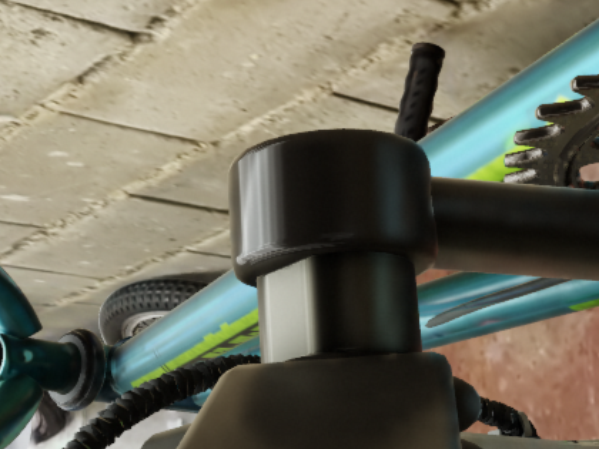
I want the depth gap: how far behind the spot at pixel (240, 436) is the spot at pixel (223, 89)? 1108 millimeters
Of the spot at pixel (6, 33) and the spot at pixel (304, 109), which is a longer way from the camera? the spot at pixel (304, 109)
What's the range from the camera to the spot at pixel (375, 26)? 1078 millimeters
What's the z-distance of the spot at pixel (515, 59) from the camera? 1147 millimeters
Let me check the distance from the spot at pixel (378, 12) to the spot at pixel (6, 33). 336 millimeters
